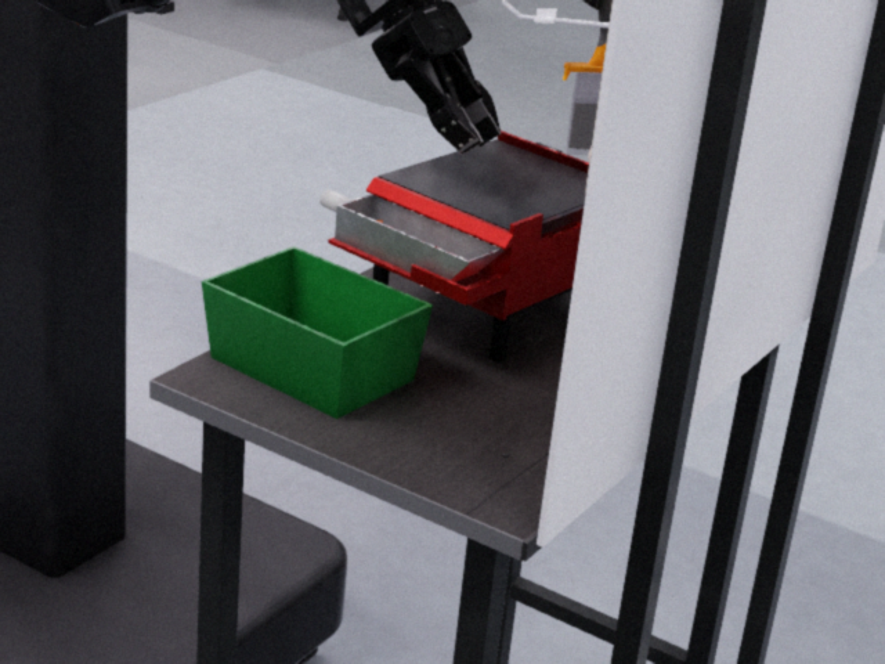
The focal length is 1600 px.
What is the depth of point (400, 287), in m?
1.70
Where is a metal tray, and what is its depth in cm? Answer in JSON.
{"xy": [353, 228], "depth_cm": 155.6}
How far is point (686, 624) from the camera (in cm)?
265.4
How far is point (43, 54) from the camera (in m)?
1.92
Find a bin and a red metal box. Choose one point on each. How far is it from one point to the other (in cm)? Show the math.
Bin: pixel (327, 311), depth ≈ 155.9 cm
Red metal box: pixel (538, 262), depth ≈ 154.5 cm
Difference across the image ≈ 21.1 cm
Depth difference = 155.9 − 154.5 = 1.4 cm
Total distance = √(difference across the image² + depth difference²) = √(21.1² + 1.4²) = 21.1 cm
